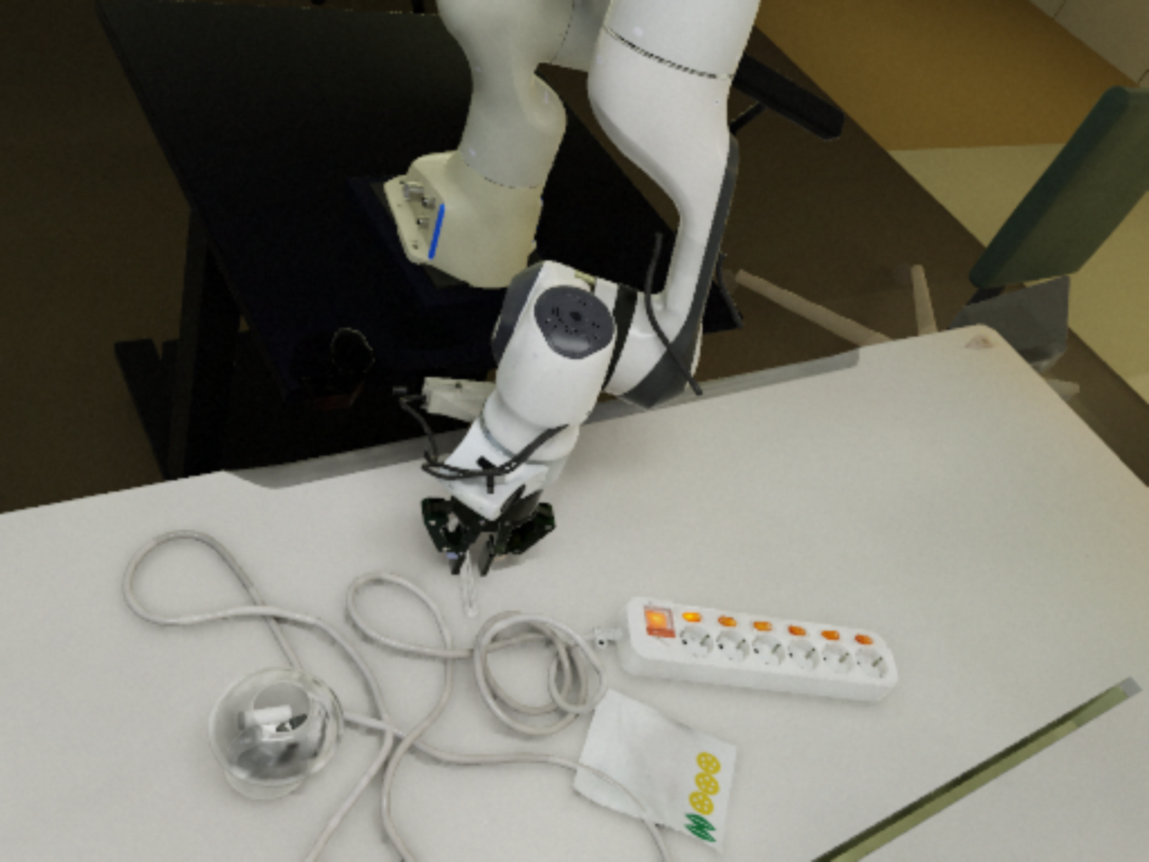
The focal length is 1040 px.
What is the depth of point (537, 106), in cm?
114.9
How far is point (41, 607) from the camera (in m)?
0.910
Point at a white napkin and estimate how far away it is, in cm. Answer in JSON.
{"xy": [647, 759], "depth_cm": 99.8}
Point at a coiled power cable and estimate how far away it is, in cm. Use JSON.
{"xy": [322, 842], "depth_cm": 81.5}
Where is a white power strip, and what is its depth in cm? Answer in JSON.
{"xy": [708, 652], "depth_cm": 108.5}
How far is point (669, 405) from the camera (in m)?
1.370
